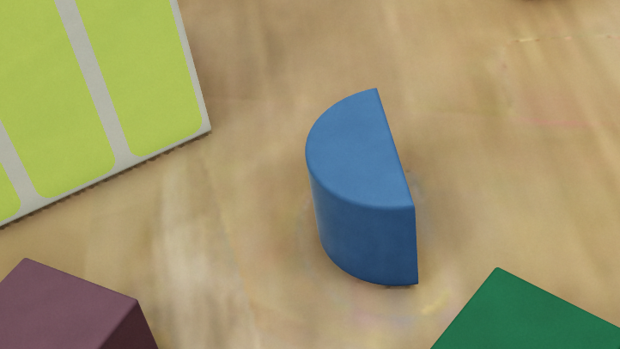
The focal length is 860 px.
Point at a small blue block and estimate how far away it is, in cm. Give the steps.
Pixel: (378, 243)
Edges: (345, 97), (377, 284)
Size in pixels = √((377 - 345)² + (284 - 97)²) = 190 px
Real size ≈ 4.0 cm
Depth = focal length × real size / size in pixels = 860 × 4.0 / 190 = 18.1 cm
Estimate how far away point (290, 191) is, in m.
0.203
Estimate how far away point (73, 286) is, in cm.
15.2
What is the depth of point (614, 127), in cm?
21.4
